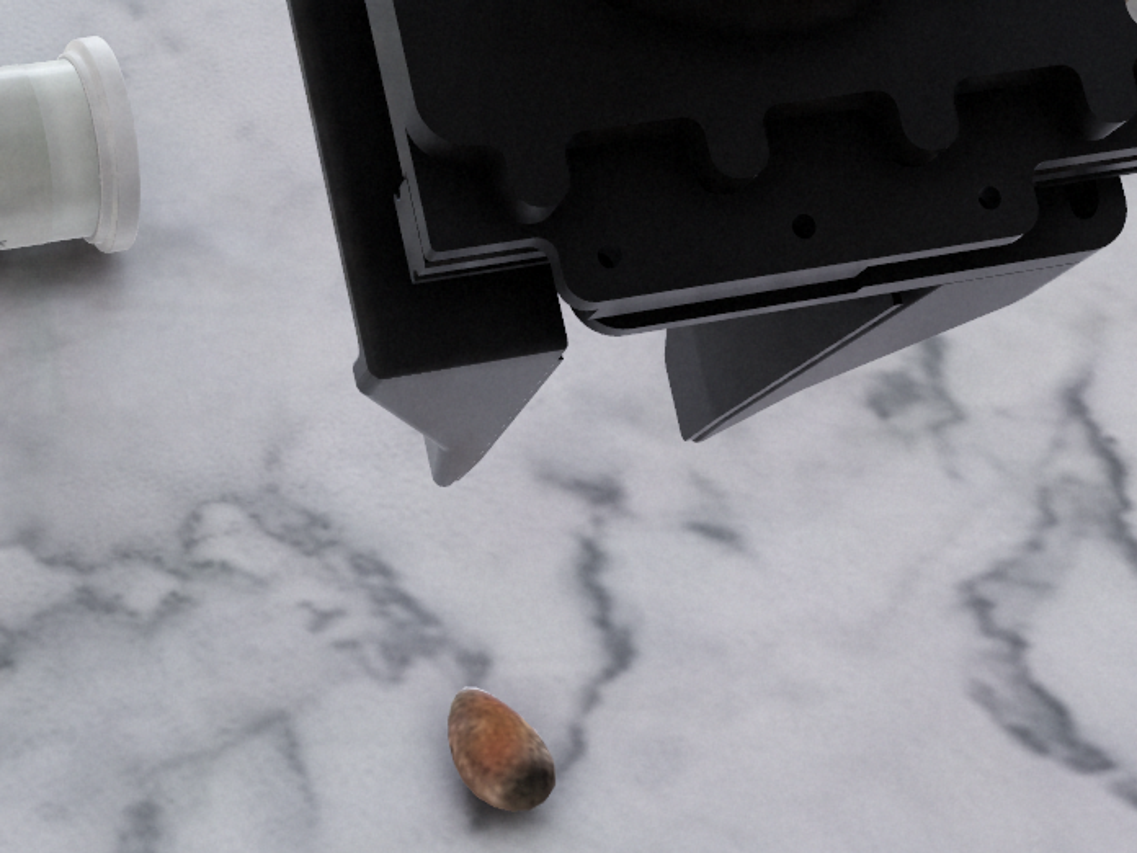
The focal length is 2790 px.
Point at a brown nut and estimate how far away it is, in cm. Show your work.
Position in the image: (520, 772)
Endpoints: (465, 785), (525, 720)
Span in the image = √((525 − 465)² + (785 − 720)²) = 88 px
Real span ≈ 1.2 cm
Distance from the camera = focal length × real span / span in the image = 2790 × 1.2 / 88 = 38.0 cm
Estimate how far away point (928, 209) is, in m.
0.275
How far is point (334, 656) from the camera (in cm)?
39.7
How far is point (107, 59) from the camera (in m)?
0.439
